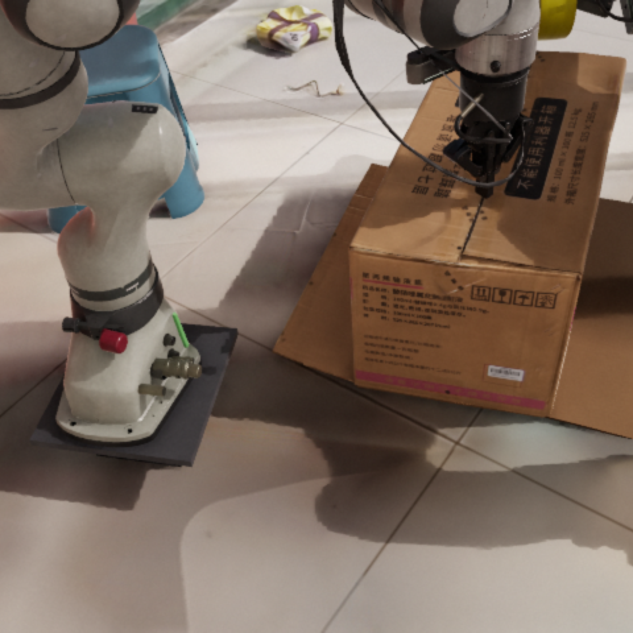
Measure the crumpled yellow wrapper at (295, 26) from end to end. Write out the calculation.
Actual size ≈ 17.7 cm
Endpoints: (260, 43), (324, 13)
Size in pixels = √((324 − 260)² + (43 − 13)²) = 71 px
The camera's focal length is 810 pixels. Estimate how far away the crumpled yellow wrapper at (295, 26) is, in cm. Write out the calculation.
Depth = focal length × actual size / size in pixels = 810 × 17.7 / 71 = 201.9 cm
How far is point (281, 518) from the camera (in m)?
1.068
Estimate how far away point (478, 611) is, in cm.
95.4
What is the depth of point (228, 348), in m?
1.157
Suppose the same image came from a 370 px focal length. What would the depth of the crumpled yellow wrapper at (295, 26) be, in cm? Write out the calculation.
Depth = focal length × actual size / size in pixels = 370 × 17.7 / 71 = 92.2 cm
